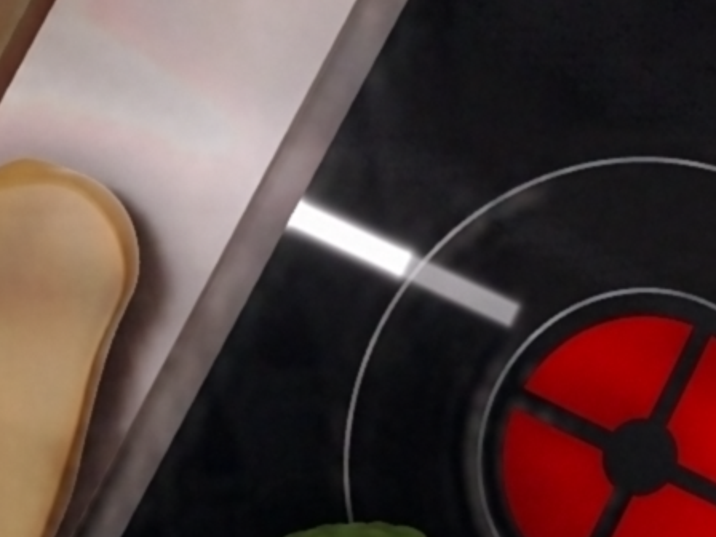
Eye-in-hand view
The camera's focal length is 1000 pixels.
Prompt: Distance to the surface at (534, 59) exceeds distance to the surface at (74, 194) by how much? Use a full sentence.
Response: Behind the surface at (74, 194), at a greater camera distance, sits the surface at (534, 59), by 0.025 meters.

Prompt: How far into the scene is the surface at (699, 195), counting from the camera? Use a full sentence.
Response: The surface at (699, 195) lies at roughly 0.179 meters from the camera.

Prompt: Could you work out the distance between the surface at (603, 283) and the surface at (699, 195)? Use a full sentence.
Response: The surface at (699, 195) lies at a distance from the surface at (603, 283) of about 0.024 meters.

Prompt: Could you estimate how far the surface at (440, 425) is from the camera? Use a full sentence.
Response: Measured from the camera, the surface at (440, 425) is 0.176 meters away.

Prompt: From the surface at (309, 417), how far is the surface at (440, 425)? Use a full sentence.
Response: The real-world distance between the surface at (309, 417) and the surface at (440, 425) is approximately 0.023 meters.

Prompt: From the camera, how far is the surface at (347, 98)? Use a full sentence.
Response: The picture puts the surface at (347, 98) at a depth of 0.172 meters.

